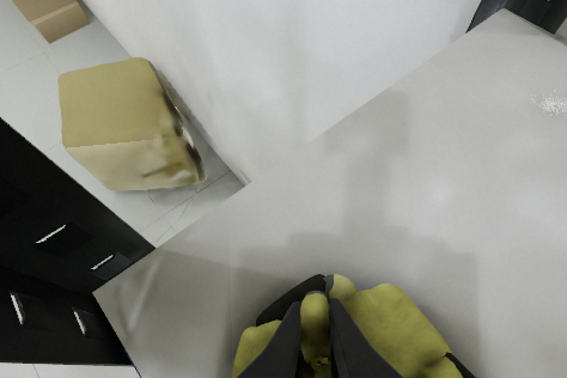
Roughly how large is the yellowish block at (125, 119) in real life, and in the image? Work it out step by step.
Real span ≈ 46.5 cm
Edge pixels: (114, 62), (140, 190)
Apparent span = √((140 - 114)² + (190 - 62)²) = 131 px
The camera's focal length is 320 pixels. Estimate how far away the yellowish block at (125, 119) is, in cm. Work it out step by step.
Depth = focal length × real span / apparent span = 320 × 46.5 / 131 = 113.6 cm
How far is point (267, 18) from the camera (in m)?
0.464
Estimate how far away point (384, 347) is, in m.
0.108
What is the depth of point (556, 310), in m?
0.139
